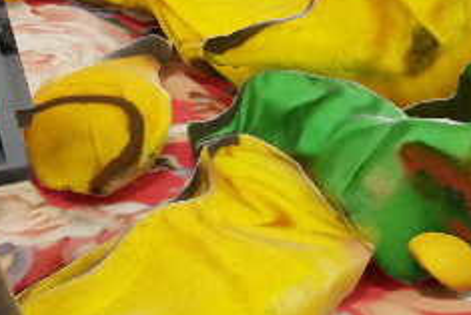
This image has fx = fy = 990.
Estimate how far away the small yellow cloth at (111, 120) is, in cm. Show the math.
True size ≈ 10.3 cm
Endpoints: (28, 157), (169, 96)
Size in the image = √((169 - 28)² + (157 - 96)²) = 154 px
Distance from the camera = focal length · true size / size in the image = 990 · 10.3 / 154 = 66.2 cm
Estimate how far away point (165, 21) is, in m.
0.774
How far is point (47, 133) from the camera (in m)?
0.667
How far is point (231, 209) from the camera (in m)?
0.568
